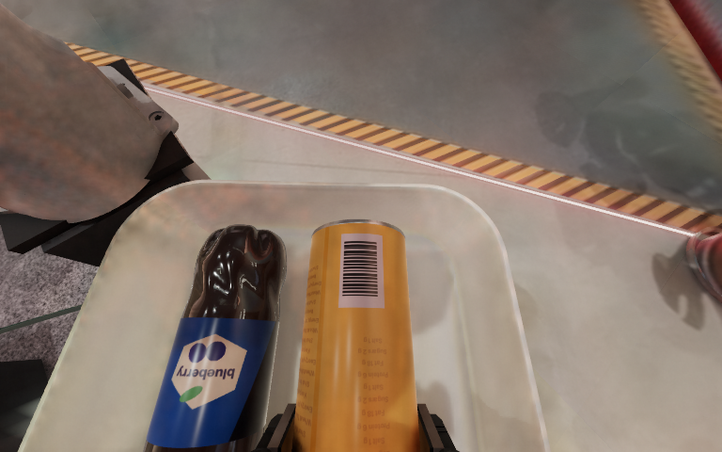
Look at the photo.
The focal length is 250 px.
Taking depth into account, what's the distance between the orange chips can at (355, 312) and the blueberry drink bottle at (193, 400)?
About 10 cm
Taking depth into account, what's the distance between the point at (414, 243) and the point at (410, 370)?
About 12 cm
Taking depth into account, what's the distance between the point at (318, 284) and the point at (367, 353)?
About 5 cm
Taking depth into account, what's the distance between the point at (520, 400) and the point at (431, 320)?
About 8 cm
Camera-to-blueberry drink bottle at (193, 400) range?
About 14 cm
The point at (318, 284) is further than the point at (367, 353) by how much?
About 2 cm
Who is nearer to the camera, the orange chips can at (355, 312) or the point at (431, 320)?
The orange chips can at (355, 312)
